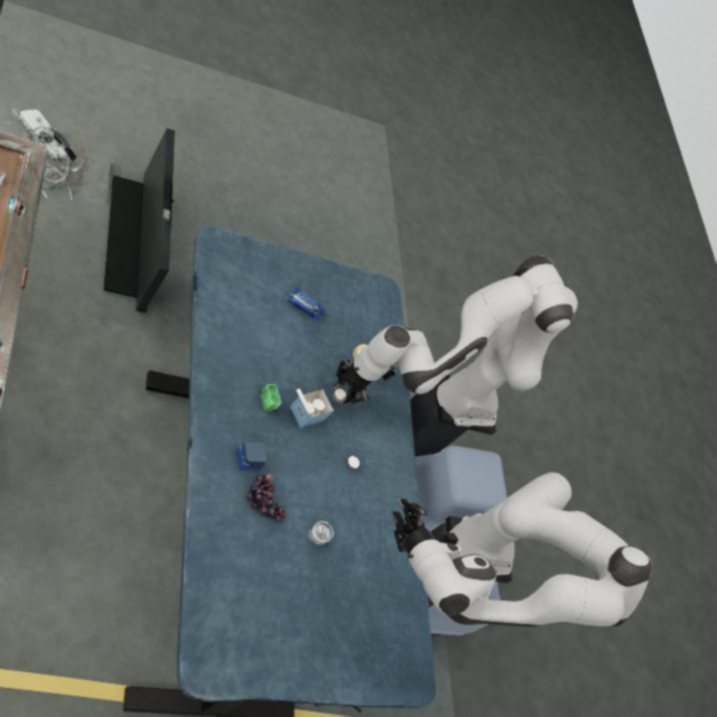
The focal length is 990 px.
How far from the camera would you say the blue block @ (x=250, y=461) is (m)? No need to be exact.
2.7 meters
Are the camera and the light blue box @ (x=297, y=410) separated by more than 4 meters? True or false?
false
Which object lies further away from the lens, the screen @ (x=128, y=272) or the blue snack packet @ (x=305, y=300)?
the screen
